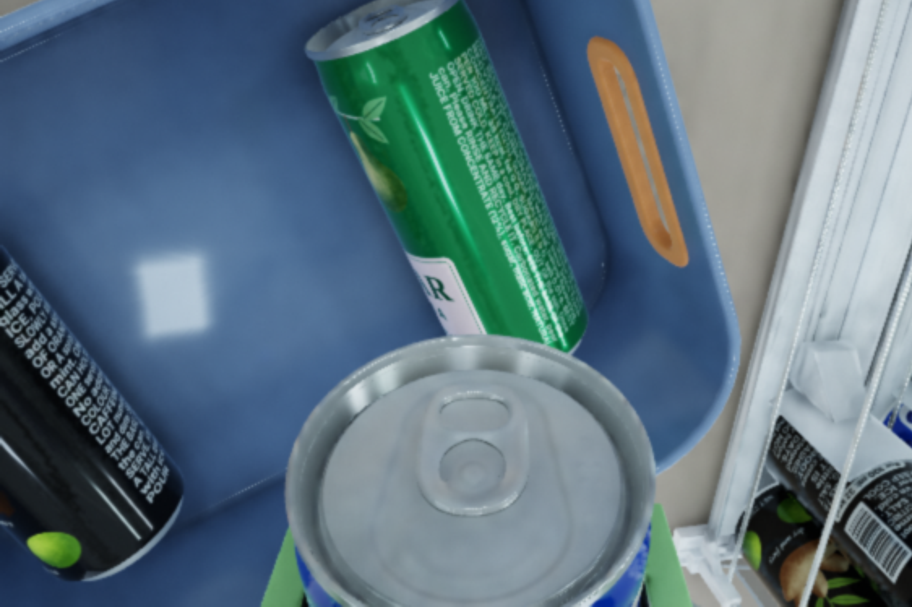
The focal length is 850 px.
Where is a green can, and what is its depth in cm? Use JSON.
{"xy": [414, 70], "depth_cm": 24.4}
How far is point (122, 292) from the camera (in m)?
0.30
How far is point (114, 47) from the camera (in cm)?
26.4
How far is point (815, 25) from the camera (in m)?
0.34
